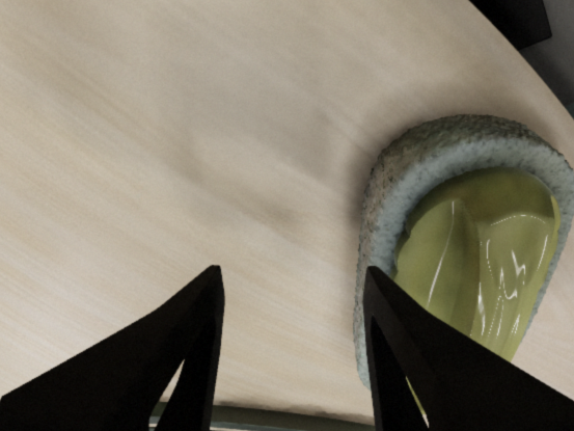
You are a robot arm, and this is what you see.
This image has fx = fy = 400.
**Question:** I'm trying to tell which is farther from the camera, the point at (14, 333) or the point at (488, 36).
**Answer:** point at (14, 333)

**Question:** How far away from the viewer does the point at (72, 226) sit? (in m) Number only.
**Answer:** 0.157

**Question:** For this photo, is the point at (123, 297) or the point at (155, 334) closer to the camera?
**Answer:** point at (155, 334)

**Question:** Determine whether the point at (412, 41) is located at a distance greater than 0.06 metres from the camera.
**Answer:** yes

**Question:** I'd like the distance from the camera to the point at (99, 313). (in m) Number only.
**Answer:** 0.185

